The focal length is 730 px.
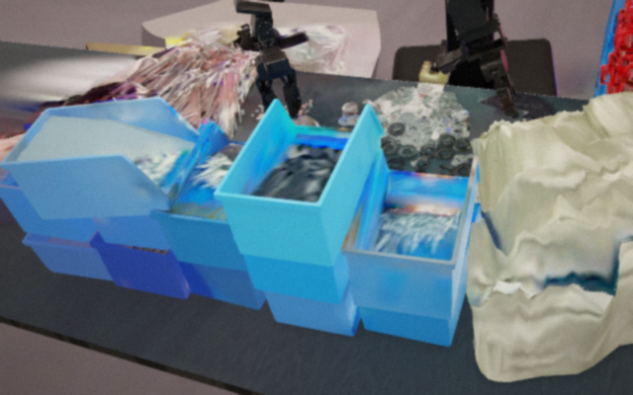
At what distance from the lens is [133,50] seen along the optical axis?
273.0 centimetres

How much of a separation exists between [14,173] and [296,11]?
1.695 meters

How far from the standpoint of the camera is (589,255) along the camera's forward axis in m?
1.213

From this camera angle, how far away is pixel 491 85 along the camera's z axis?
2450 millimetres

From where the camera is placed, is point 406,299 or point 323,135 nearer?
point 406,299

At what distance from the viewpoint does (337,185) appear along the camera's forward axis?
4.075 ft

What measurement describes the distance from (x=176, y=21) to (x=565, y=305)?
2.166 metres

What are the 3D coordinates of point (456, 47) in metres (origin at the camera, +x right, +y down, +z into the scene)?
(0.455, -0.488, 2.363)

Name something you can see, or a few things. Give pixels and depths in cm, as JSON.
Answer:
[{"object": "filled blue parts bin", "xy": [306, 205], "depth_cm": 116.7}]

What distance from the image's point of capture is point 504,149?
155.1cm

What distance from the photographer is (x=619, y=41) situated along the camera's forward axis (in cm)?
194.9

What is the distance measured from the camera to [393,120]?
77.65 inches

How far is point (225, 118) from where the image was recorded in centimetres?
209.0

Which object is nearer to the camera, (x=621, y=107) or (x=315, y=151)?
(x=315, y=151)

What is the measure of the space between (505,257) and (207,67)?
127.7 centimetres

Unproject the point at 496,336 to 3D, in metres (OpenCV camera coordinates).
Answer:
(0.314, 0.243, 1.272)

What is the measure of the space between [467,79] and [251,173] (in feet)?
4.327

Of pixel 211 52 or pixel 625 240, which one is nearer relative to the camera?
pixel 625 240
